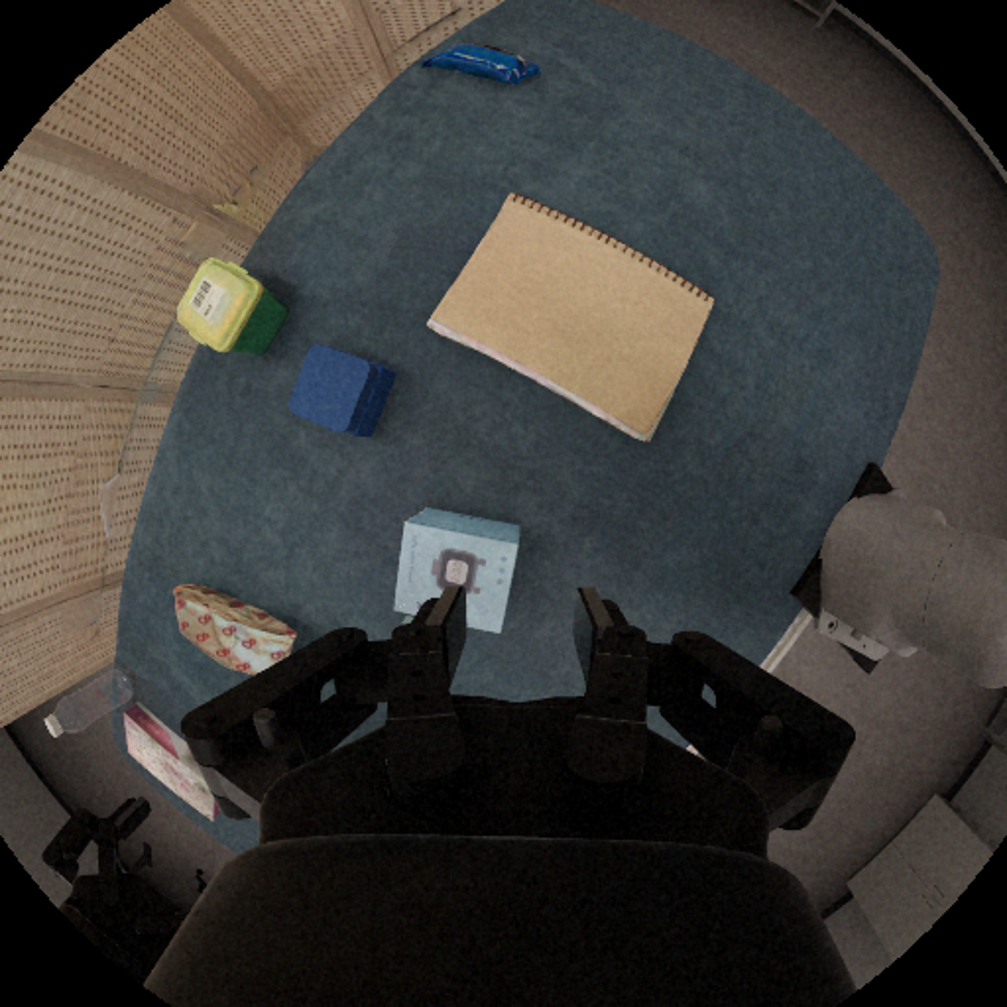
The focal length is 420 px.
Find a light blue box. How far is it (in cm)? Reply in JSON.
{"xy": [443, 563], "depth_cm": 28.9}
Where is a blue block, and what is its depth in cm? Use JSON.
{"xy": [349, 402], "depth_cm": 29.2}
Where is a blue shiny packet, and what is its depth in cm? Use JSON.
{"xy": [506, 67], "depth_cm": 27.1}
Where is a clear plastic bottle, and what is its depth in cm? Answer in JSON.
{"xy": [105, 689], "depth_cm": 36.8}
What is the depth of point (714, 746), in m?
0.08
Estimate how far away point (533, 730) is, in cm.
7.0
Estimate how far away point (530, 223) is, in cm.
30.9
